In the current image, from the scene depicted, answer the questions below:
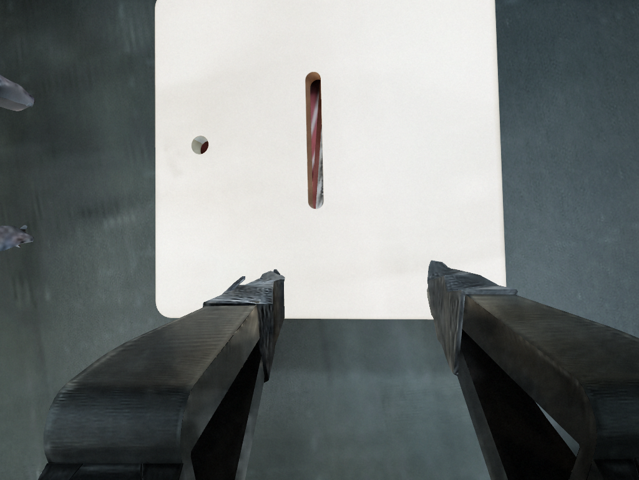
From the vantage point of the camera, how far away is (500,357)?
9.7 centimetres

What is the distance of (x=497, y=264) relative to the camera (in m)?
0.194

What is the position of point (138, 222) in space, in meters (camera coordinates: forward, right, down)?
(0.352, -0.127, -0.012)

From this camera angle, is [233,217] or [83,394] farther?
[233,217]

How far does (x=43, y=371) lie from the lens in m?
0.362

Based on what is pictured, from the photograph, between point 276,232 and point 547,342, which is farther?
point 276,232

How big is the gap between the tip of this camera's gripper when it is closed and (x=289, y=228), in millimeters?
70

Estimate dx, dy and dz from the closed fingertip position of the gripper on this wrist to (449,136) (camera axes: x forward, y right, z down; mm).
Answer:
(52, 42, -52)

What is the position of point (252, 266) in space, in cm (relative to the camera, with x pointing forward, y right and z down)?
(21.5, -2.9, 1.1)

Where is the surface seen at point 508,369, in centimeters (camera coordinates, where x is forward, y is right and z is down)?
(9.4, 3.5, 2.4)

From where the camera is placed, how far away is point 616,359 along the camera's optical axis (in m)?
0.077

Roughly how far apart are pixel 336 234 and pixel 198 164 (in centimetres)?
7.0

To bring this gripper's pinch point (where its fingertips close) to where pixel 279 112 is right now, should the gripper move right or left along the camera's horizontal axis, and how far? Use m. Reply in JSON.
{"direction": "left", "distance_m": 0.027}

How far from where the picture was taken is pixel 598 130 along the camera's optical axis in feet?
0.953

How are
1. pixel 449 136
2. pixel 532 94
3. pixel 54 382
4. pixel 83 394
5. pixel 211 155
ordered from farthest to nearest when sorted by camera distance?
pixel 54 382 > pixel 532 94 > pixel 211 155 > pixel 449 136 > pixel 83 394

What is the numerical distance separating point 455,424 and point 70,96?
34.7cm

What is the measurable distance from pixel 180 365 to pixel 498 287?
75 mm

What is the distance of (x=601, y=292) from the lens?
0.938 feet

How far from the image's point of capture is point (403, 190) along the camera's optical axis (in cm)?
20.3

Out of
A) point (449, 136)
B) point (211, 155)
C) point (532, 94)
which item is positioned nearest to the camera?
point (449, 136)

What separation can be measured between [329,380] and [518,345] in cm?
24.0

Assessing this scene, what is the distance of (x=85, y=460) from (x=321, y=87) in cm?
17.4

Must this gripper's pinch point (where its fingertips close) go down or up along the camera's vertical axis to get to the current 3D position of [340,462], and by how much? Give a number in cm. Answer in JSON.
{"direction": "down", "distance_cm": 12.7}

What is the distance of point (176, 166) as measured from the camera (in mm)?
225

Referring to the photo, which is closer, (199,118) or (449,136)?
(449,136)

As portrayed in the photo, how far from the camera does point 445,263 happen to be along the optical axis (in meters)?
0.198

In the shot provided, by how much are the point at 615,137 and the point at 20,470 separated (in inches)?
17.74
